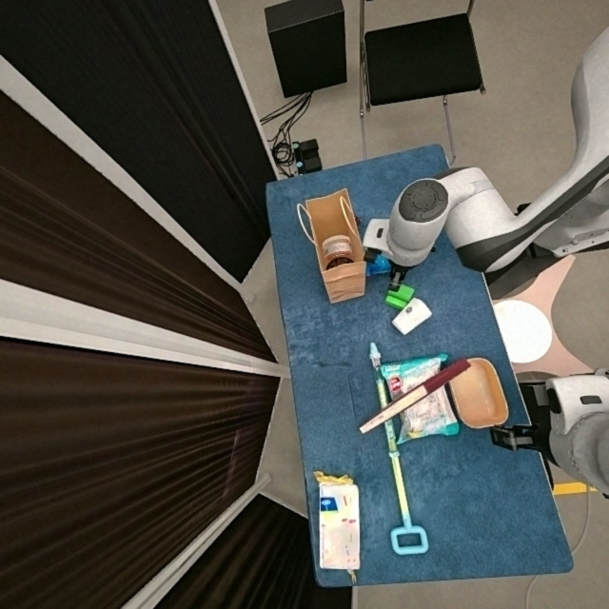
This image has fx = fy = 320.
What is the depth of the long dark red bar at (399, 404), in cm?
82.4
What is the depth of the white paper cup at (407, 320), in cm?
83.9
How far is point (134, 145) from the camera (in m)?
0.801
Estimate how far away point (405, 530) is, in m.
0.785
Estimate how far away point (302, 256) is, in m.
1.041
